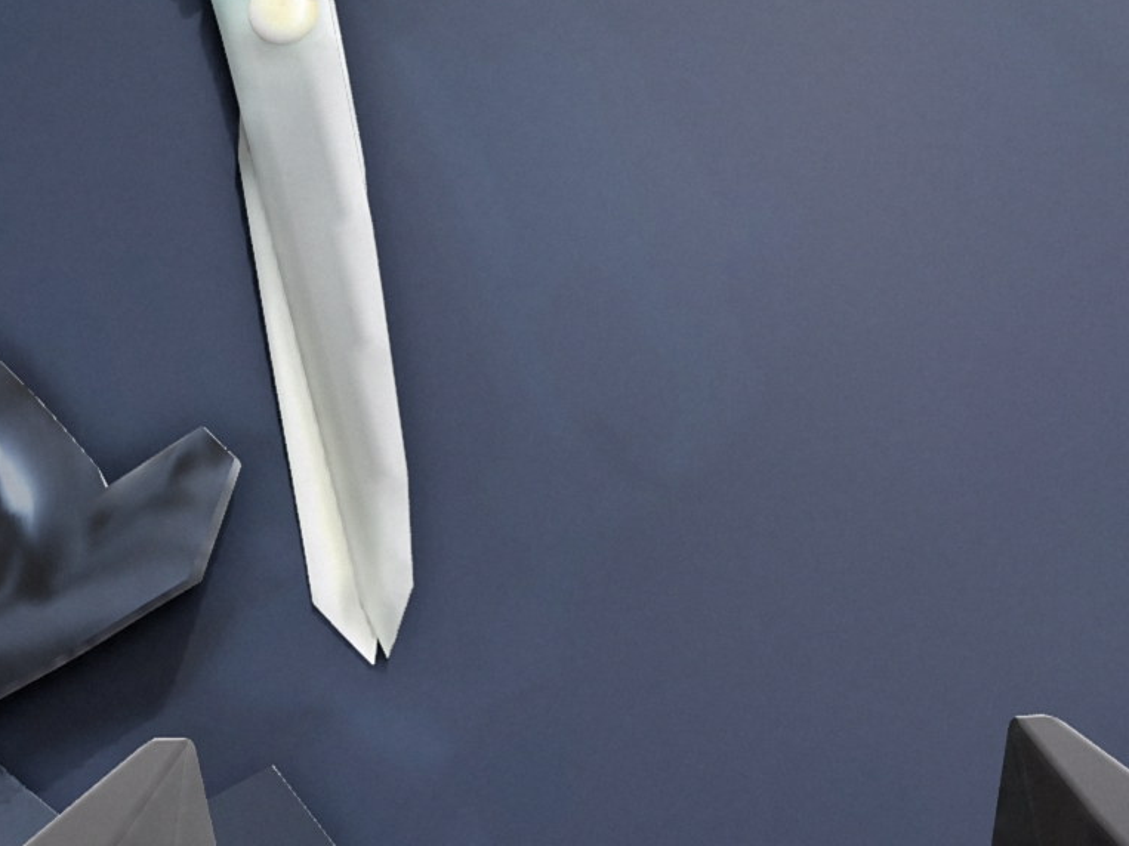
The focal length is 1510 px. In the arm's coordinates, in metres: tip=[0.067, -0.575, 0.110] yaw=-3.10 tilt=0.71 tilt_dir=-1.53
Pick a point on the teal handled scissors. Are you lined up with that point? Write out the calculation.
Teal handled scissors: at (278, 49)
Going straight down, the gripper lands at: (595, 739)
Error right in the image: about -0.051 m
Error up in the image: about 0.118 m
Image right, in the arm's axes = (cos(yaw), sin(yaw)) = (cos(-3.10), sin(-3.10)) = (-0.999, -0.042)
Image up, in the arm's axes = (-sin(yaw), cos(yaw)) = (0.042, -0.999)
Move = error right * image right + error up * image up = -0.051 * (-0.999, -0.042) + 0.118 * (0.042, -0.999) = (0.056, -0.116) m
Goal = tip + move = (0.067, -0.575) + (0.056, -0.116) = (0.123, -0.691) m
Length of the move = sqrt(0.056^2 + (-0.116)^2) = 0.129 m
Lined up (within 0.02 m)? 0.129 >= 0.02, so no
